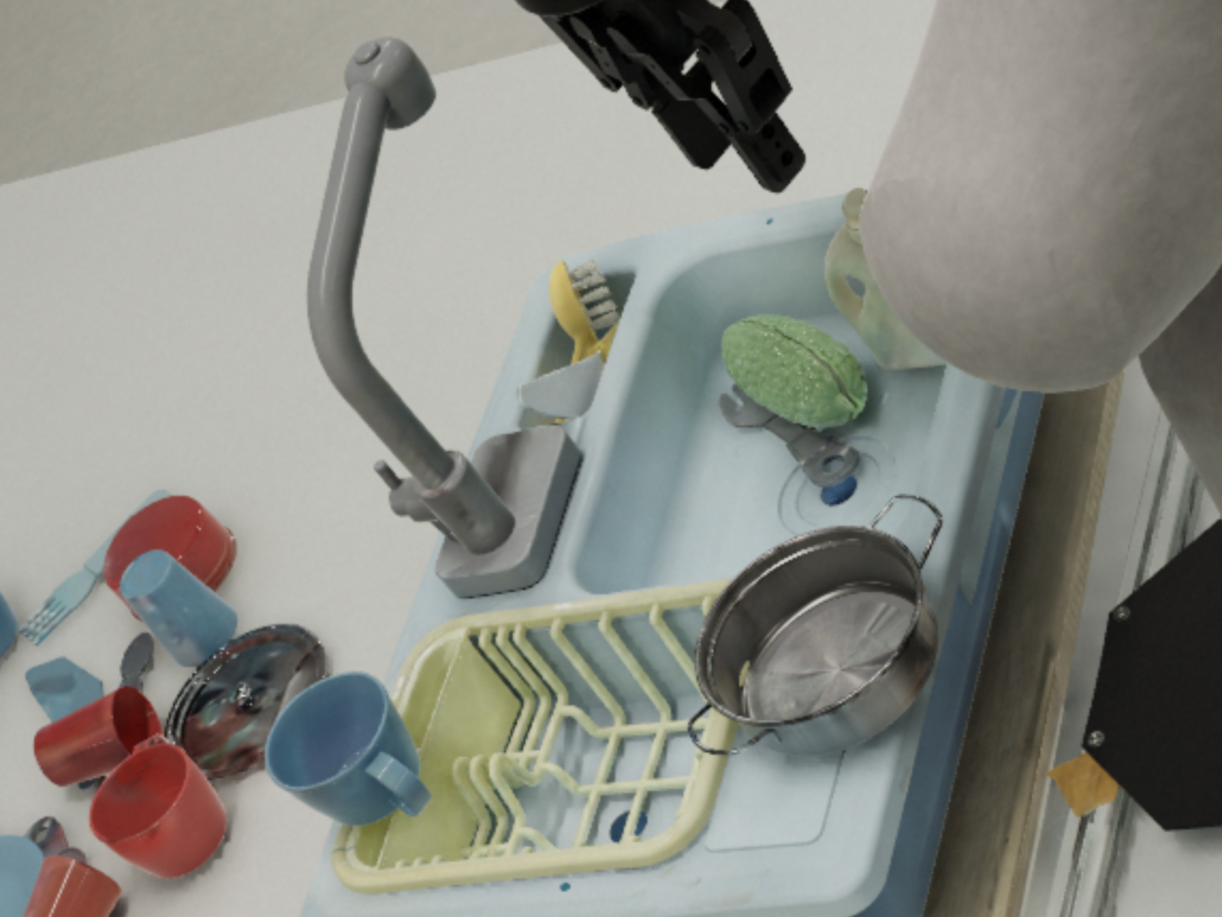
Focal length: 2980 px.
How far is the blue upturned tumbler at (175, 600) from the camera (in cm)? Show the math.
True size ≈ 6.3 cm
Edge pixels: (139, 555), (217, 651)
Size in pixels = √((217 - 139)² + (651 - 555)²) = 124 px
Depth = focal length · true size / size in pixels = 2980 · 6.3 / 124 = 151.4 cm
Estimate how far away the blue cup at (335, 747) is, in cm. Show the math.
True size ≈ 6.5 cm
Edge pixels: (306, 688), (373, 822)
Size in pixels = √((373 - 306)² + (822 - 688)²) = 150 px
Depth = focal length · true size / size in pixels = 2980 · 6.5 / 150 = 129.1 cm
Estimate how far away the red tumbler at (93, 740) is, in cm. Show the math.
True size ≈ 6.4 cm
Edge pixels: (41, 768), (154, 709)
Size in pixels = √((154 - 41)² + (768 - 709)²) = 127 px
Depth = focal length · true size / size in pixels = 2980 · 6.4 / 127 = 150.2 cm
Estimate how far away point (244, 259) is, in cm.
177.8
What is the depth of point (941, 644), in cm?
118.5
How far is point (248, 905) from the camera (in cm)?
142.0
